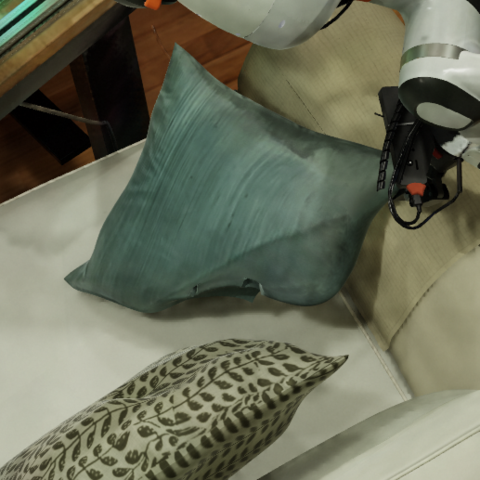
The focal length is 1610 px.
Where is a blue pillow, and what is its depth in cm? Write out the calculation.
Position in the image: (203, 208)
Edge pixels: (133, 169), (351, 272)
Apparent size = √((351 − 133)² + (272 − 169)²) = 241 px
True size ≈ 33.8 cm
Distance from the camera = focal length × true size / apparent size = 1610 × 33.8 / 241 = 225.8 cm
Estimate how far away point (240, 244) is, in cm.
218.8
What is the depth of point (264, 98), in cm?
245.9
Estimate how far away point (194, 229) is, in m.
2.204
